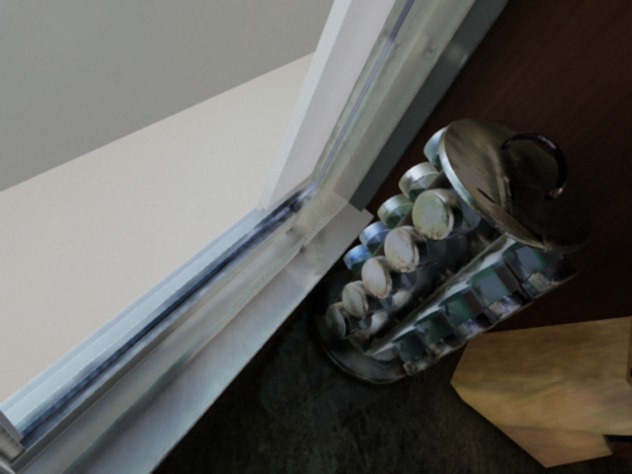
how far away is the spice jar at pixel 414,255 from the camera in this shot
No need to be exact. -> That's 39 centimeters.
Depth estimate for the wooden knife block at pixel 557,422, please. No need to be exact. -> Roughly 53 centimeters from the viewpoint.
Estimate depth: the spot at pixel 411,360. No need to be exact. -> Close to 53 centimeters.
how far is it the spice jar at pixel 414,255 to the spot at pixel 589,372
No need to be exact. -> Straight line: 27 centimeters.
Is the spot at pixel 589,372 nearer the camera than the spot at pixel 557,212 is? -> no
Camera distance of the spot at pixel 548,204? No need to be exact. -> About 37 centimeters.
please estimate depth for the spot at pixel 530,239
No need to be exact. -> Looks like 34 centimeters.
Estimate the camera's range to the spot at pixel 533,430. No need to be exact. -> Roughly 56 centimeters.
